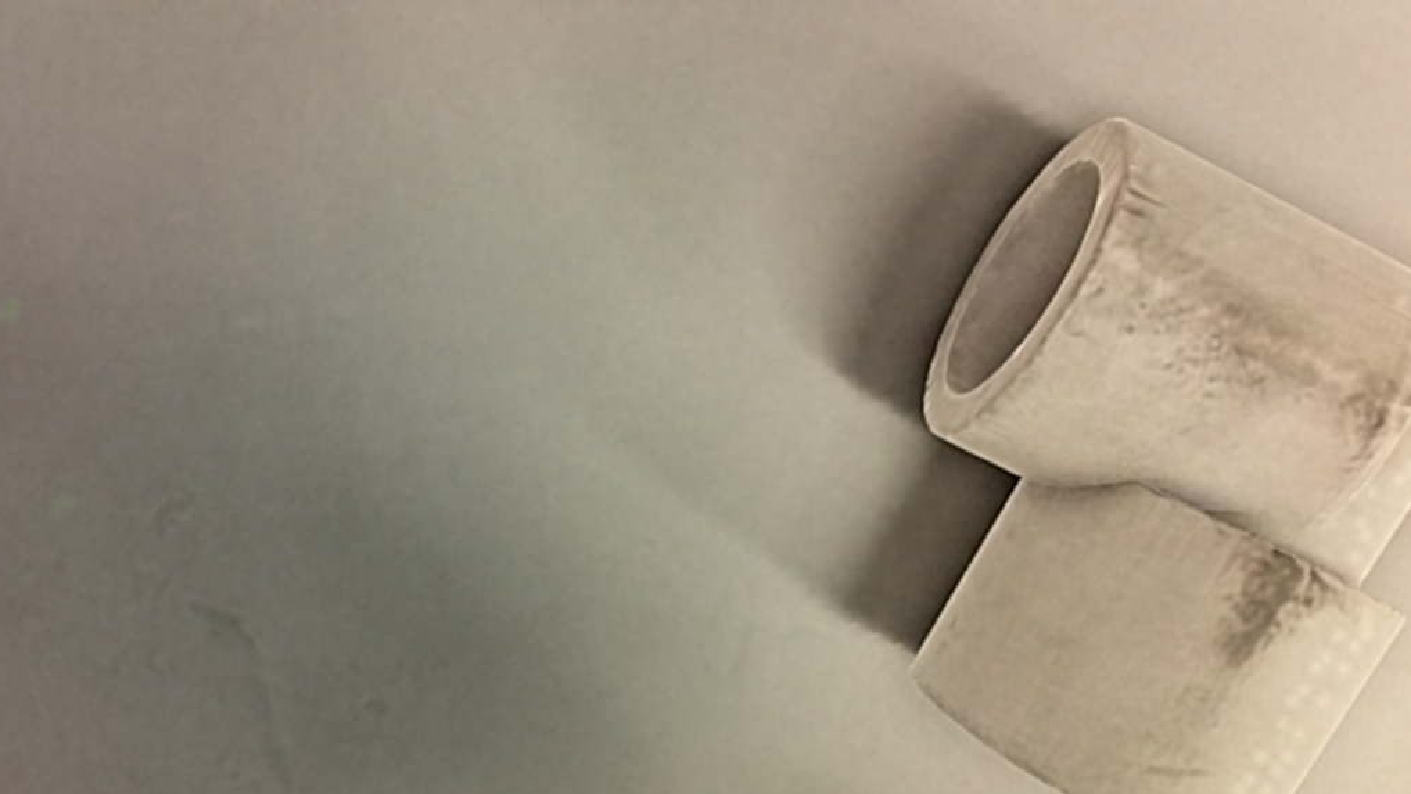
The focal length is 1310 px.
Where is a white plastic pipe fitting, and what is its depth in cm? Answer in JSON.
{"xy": [1195, 585], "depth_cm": 11.7}
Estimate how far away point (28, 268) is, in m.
0.14
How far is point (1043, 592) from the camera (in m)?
0.12
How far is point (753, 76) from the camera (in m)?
0.14
